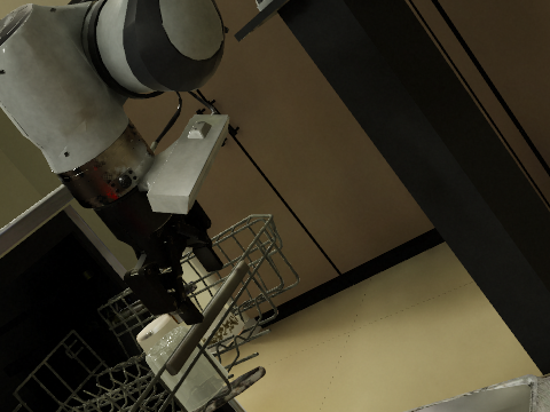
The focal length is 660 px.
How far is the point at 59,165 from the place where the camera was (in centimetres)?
60.2

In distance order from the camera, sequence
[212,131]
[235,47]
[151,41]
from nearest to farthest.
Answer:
[151,41], [212,131], [235,47]

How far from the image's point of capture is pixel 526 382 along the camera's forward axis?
96.6cm

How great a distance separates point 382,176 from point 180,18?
1462 millimetres

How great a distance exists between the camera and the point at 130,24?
0.547 m

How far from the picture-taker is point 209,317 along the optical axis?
0.775 meters

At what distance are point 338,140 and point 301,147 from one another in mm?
119

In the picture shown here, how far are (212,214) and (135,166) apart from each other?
1.610 metres

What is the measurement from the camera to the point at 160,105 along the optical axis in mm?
2094

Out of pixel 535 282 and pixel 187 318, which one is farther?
pixel 535 282

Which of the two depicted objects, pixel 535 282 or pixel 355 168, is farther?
pixel 355 168

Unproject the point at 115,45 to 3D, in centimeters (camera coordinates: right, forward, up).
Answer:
(-13.9, 57.1, 14.0)

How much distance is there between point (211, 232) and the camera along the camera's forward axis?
226.4 centimetres

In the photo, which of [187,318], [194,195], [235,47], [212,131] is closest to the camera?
[194,195]

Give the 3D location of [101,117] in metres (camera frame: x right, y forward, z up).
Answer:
(-0.158, 0.596, 0.081)

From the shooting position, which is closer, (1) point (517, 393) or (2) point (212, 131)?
(2) point (212, 131)

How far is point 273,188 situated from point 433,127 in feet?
3.917

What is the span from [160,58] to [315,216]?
1568mm

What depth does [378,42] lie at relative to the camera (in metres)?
0.913

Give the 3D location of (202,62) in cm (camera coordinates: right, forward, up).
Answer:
(-6.3, 56.7, 12.4)

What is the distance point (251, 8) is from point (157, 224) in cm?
132.8

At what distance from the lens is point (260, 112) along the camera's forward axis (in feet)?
6.522

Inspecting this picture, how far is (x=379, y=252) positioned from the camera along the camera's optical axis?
2.077 m
